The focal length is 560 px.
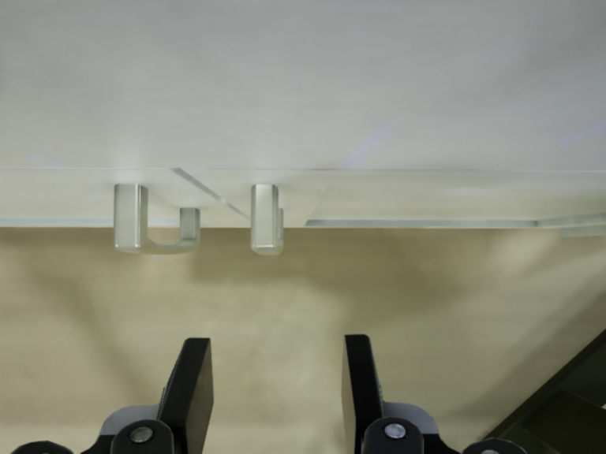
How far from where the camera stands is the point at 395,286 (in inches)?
34.87

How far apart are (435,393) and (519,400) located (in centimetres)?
13.4

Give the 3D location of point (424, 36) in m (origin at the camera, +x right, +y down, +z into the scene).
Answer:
(0.016, -0.025, 0.074)

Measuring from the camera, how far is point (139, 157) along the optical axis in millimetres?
174

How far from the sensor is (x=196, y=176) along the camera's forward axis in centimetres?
22.0

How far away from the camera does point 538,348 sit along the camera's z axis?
2.908ft

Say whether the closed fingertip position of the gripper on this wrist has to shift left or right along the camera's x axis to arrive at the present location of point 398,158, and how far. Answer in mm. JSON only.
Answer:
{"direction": "right", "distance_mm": 37}

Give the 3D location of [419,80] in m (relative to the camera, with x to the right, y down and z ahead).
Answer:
(0.020, -0.025, 0.093)

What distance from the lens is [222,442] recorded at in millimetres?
872

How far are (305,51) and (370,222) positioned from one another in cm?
66.4

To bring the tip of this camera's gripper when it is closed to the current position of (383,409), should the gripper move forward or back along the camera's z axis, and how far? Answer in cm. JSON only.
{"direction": "back", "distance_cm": 3.1}

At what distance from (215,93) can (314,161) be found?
8.2cm

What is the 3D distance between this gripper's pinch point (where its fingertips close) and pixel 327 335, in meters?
0.74

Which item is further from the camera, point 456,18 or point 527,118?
point 527,118

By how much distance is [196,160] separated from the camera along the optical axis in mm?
180

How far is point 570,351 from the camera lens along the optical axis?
34.93 inches

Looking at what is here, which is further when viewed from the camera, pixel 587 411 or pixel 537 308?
pixel 537 308

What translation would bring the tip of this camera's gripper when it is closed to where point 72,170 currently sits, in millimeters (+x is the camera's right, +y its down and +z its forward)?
(-78, -59, 47)

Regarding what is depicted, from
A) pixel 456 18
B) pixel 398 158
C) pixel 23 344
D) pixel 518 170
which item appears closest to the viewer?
pixel 456 18

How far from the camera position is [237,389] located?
87.5 centimetres

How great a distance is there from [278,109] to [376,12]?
4.9 cm

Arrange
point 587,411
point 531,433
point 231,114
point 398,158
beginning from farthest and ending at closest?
point 531,433, point 587,411, point 398,158, point 231,114

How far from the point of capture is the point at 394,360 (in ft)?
2.89

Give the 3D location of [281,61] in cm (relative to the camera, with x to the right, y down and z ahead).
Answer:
(-0.3, -2.5, 8.4)

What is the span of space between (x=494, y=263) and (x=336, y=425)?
1.178 feet

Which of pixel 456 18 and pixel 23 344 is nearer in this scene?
pixel 456 18

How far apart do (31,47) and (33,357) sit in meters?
0.91
